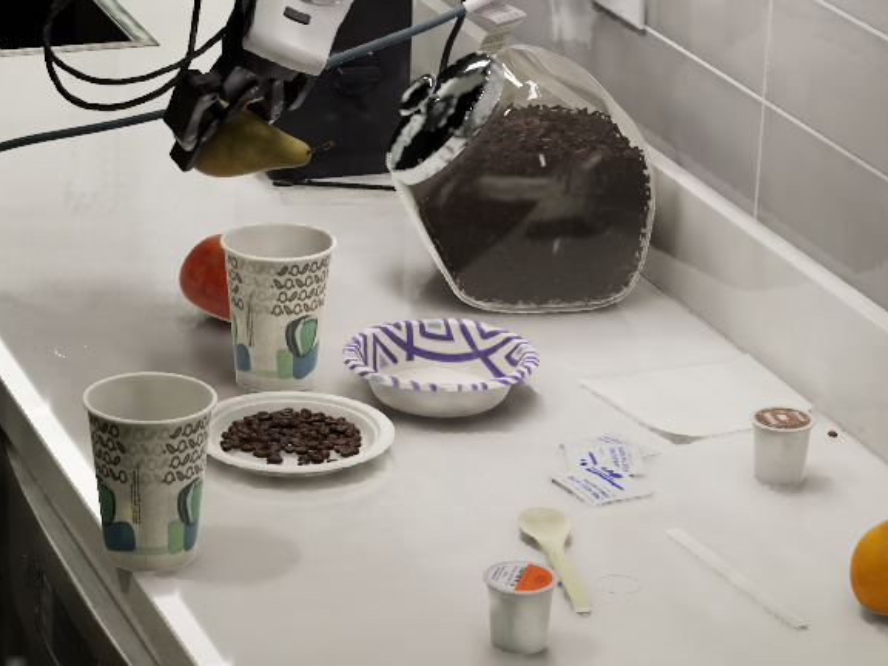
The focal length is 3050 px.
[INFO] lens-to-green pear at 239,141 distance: 2.4 m
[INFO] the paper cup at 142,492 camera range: 2.0 m
